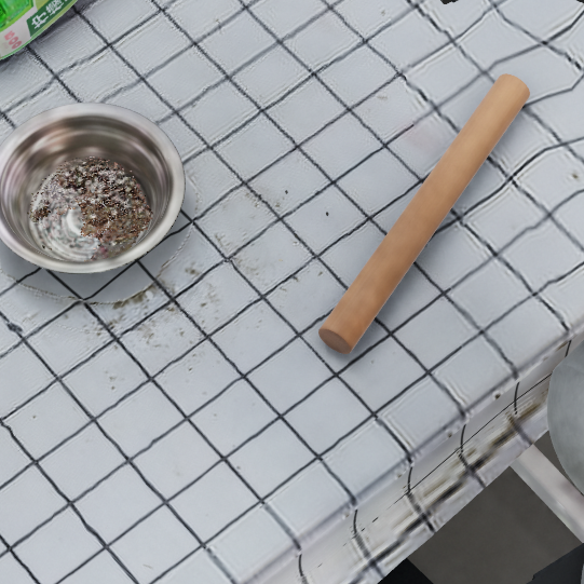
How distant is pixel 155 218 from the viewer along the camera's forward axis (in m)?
1.685

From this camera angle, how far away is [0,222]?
1668 millimetres

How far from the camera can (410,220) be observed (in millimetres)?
1685

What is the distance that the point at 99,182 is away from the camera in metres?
1.729
